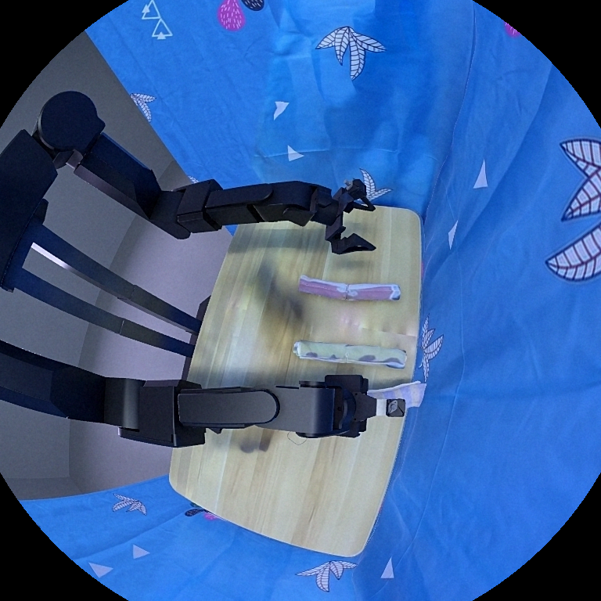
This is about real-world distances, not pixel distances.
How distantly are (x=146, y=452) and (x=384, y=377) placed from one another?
1.81 m

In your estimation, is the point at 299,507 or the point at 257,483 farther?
the point at 257,483

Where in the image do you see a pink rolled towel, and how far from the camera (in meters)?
[354,294], 0.570 meters

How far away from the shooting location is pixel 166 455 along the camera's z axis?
1236 mm

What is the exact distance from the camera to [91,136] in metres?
0.22

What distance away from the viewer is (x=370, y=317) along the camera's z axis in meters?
0.57

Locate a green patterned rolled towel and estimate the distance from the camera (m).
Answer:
[384, 357], 0.494 m

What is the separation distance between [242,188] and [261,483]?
680 millimetres

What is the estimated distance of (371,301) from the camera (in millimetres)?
586

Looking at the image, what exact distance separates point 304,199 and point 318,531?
0.76 m

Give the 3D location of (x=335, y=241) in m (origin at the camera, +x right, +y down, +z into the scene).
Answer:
(0.070, -0.120, 0.469)

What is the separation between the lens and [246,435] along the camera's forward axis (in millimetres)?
526

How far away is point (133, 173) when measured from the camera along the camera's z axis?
1.114 ft

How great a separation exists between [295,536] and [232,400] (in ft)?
1.62

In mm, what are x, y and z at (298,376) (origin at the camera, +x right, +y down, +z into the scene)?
(-5, 183, 558)

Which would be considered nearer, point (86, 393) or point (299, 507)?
point (86, 393)

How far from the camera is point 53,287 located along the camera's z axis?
0.30 m

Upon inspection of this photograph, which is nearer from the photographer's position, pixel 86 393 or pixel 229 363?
pixel 86 393

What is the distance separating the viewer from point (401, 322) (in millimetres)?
549
